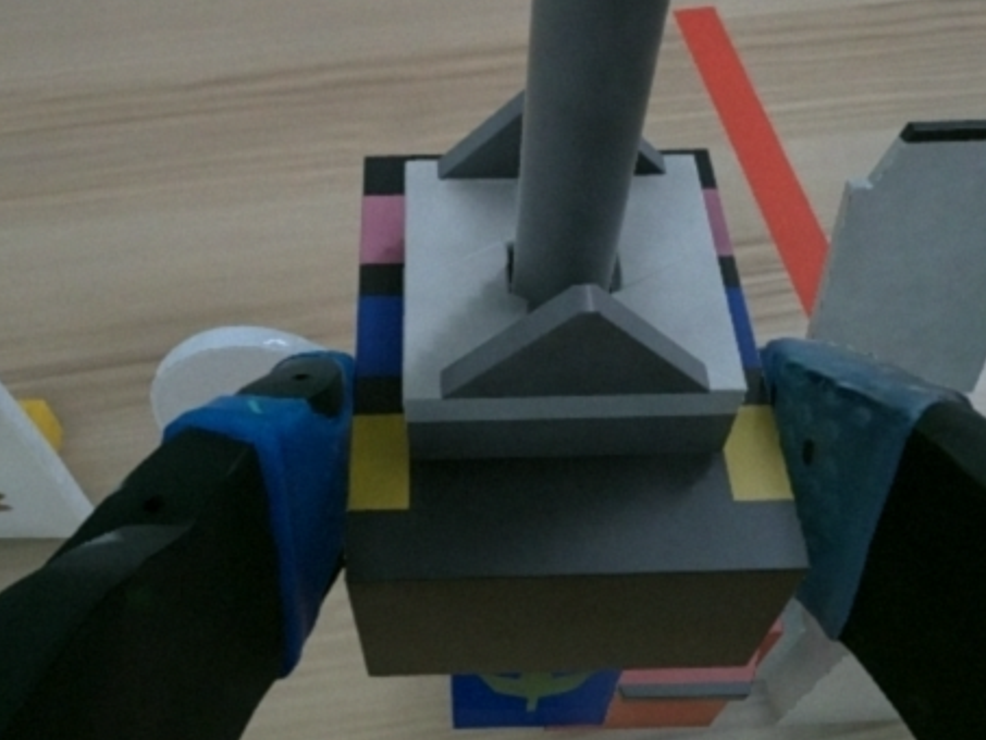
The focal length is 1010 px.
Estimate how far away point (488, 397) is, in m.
0.093
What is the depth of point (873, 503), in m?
0.095
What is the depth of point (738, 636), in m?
0.109
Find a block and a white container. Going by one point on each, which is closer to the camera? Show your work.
Block: pixel (617, 451), depth ~ 10.2 cm
White container: pixel (893, 249), depth ~ 22.7 cm
Comparison: 10.2 < 22.7
Closer to the camera: block
